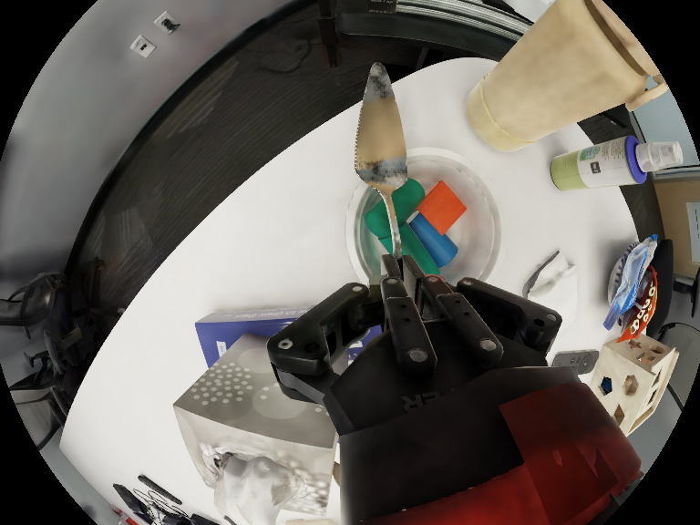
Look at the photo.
Operator: How far does the camera sit from the tissue at (x=261, y=488)? Use m.
Robot: 0.100 m
Operator: Range to the spot at pixel (x=116, y=335)? Use m.
Robot: 0.315 m
Operator: Looking at this photo, is the metal serving utensil at (x=389, y=173) or the spot at pixel (x=448, y=45) farther from where the picture was taken?
Robot: The spot at pixel (x=448, y=45)
